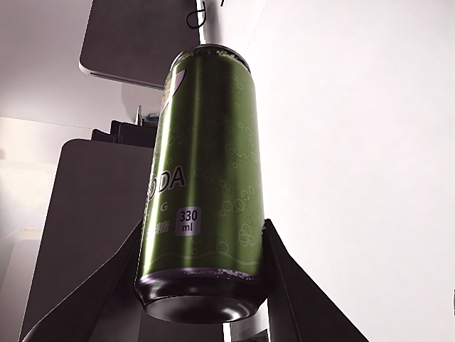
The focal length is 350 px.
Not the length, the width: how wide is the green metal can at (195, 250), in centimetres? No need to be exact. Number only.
5
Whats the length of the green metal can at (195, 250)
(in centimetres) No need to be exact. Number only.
15
